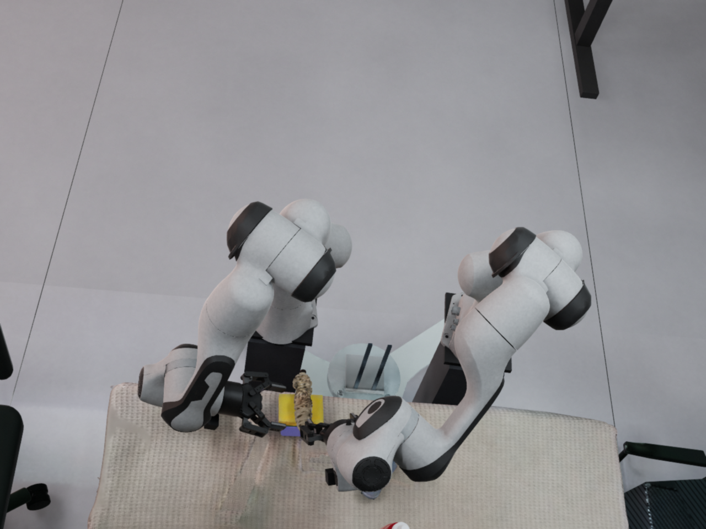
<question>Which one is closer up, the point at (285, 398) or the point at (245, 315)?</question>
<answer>The point at (245, 315).</answer>
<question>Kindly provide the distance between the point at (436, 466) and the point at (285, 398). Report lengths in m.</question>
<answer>0.54 meters.</answer>
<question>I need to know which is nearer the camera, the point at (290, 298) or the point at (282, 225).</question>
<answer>The point at (282, 225).</answer>
